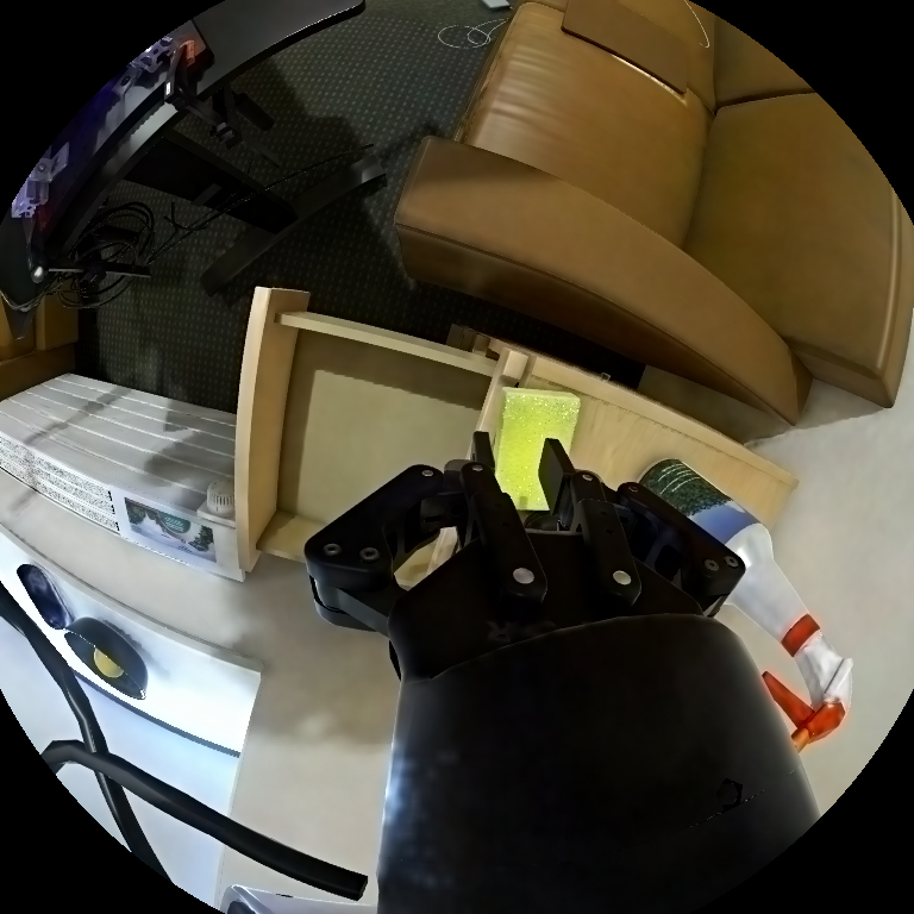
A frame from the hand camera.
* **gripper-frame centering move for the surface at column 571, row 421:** Right: 0.07m, then down: 0.03m
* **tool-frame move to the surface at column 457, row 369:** Left: 0.04m, then down: 0.03m, then forward: 0.32m
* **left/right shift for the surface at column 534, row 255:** Right: 0.04m
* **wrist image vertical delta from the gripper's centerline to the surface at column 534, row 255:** Up: 0.12m
